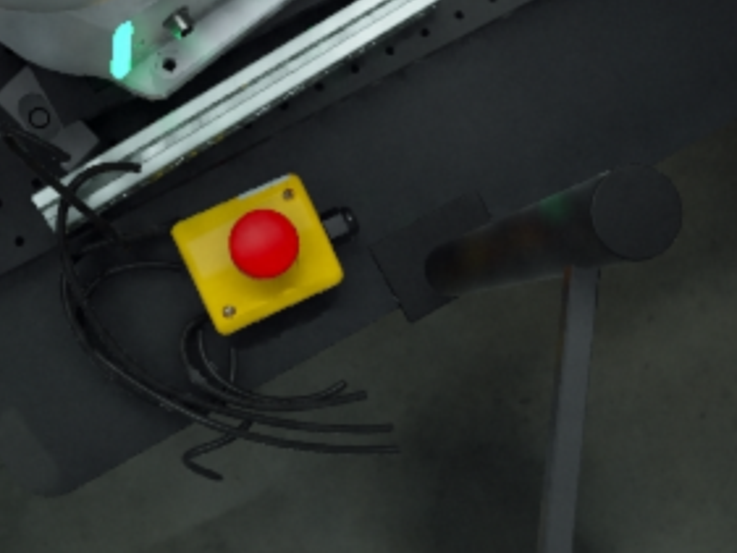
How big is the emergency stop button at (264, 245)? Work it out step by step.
True span: about 3.8 cm
Opposite edges: (228, 245), (298, 245)
Apparent span = 298 - 228 = 70 px
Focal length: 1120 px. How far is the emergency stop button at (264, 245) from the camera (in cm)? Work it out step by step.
Depth = focal length * true span / apparent span = 1120 * 3.8 / 70 = 60.8 cm
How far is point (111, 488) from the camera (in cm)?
158.3
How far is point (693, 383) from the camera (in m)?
1.753
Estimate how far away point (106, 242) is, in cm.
66.1
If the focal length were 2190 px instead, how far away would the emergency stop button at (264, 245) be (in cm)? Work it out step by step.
Depth = focal length * true span / apparent span = 2190 * 3.8 / 70 = 118.9 cm
